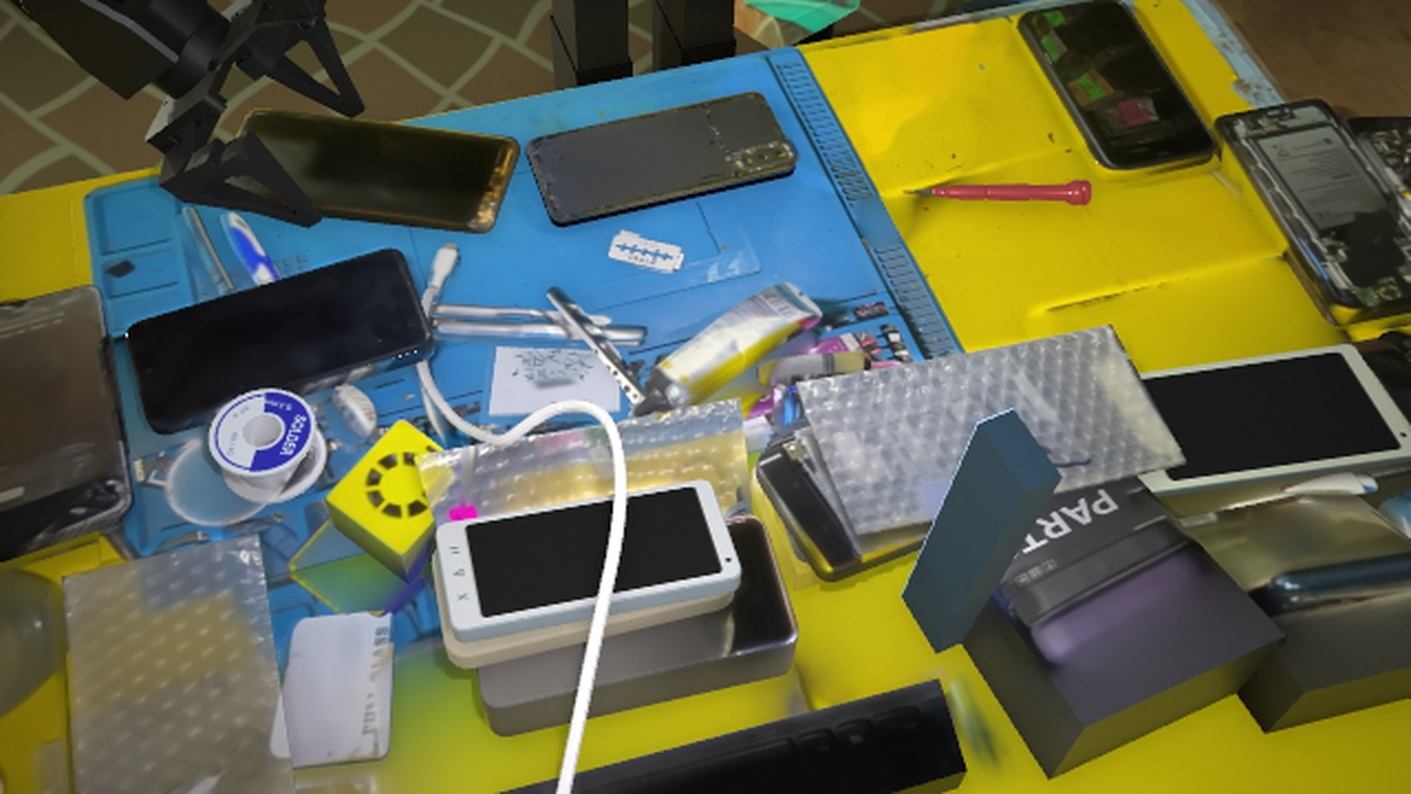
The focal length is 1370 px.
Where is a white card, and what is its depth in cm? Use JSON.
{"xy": [340, 724], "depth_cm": 65.6}
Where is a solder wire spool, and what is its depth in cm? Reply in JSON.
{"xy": [283, 457], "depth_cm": 71.0}
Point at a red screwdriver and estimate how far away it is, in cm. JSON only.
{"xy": [1074, 188], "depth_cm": 86.5}
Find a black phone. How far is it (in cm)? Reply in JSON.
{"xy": [309, 340], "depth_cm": 76.5}
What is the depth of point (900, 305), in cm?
82.1
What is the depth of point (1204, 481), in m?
0.690
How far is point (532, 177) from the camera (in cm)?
87.2
